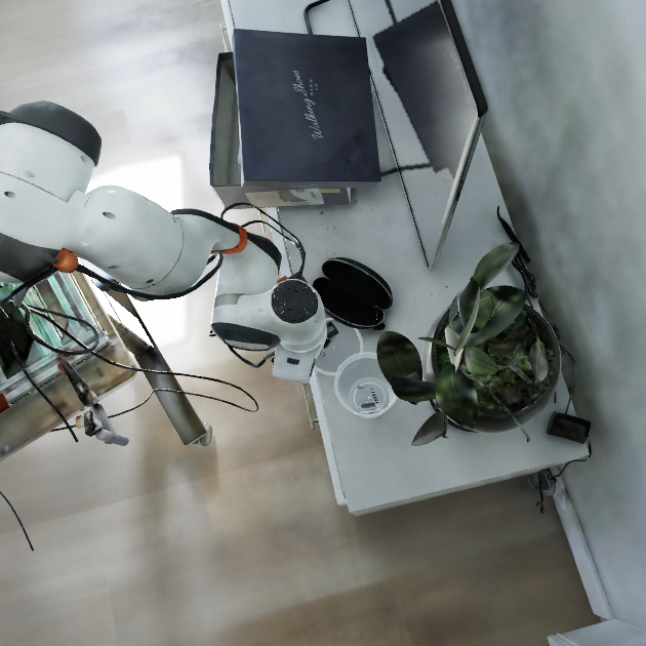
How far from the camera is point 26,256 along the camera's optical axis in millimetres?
789

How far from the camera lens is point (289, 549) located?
189.9 centimetres

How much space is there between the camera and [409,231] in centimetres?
147.2

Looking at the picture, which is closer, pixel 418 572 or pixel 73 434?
pixel 73 434

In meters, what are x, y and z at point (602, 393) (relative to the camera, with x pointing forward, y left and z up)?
(1.361, -0.536, -0.135)

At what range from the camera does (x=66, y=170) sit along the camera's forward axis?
2.647 ft

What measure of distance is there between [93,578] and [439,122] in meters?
1.53

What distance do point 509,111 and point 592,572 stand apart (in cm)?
110.8

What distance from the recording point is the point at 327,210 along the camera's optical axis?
1498mm

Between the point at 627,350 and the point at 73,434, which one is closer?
the point at 627,350

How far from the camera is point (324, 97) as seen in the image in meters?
1.40

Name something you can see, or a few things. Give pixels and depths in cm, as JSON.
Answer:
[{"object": "black charger", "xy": [575, 430], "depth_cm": 130.5}, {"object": "potted plant", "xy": [515, 377], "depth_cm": 117.0}, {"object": "black glasses case", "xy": [356, 288], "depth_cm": 142.4}, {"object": "navy shoe box lid", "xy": [285, 75], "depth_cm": 138.6}, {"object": "black television", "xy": [430, 75], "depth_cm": 103.8}]

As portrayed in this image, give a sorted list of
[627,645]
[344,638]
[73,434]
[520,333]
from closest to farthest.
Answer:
[520,333] → [73,434] → [627,645] → [344,638]

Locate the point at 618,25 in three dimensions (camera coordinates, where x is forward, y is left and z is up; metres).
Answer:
(0.940, -0.392, 0.395)

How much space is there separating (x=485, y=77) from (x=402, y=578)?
1.25 metres

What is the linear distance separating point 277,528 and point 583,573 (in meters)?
0.80

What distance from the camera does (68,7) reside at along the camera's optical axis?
2.44 meters

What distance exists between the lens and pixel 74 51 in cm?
238.7
